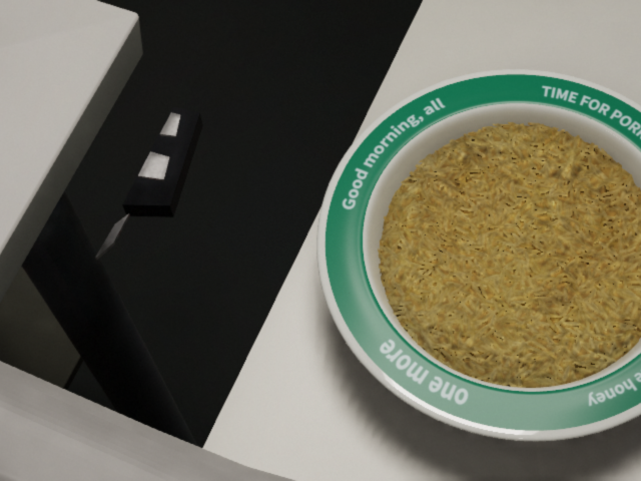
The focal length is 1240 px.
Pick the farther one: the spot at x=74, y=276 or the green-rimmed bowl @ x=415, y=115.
the spot at x=74, y=276
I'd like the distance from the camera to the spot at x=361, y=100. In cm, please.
roughly 146.0 centimetres
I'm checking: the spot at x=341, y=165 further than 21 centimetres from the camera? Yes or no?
yes
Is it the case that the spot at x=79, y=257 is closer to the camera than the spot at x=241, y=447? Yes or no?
no
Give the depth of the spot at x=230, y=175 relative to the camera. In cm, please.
roughly 142.4 centimetres
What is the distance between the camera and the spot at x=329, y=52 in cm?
roughly 149.3 centimetres
